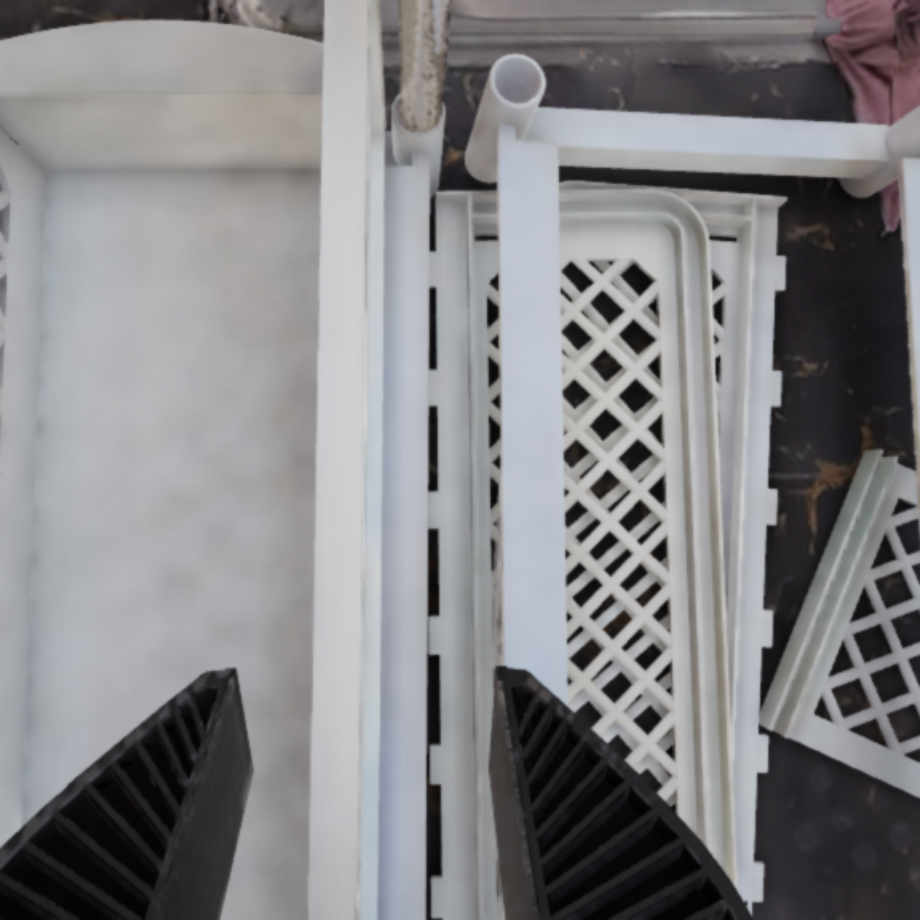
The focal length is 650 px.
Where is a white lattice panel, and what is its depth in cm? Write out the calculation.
Location: (705, 745)
Edges: (626, 190), (651, 755)
Size in the image = sqrt((651 - 626)^2 + (755 - 190)^2) = 566 px
Real size: about 24.0 cm
Depth = focal length * real size / size in the image = 650 * 24.0 / 566 = 27.6 cm
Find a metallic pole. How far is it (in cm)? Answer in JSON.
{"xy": [416, 34], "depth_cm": 19.1}
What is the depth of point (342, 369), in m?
0.134
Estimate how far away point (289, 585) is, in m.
0.247
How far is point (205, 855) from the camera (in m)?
0.088
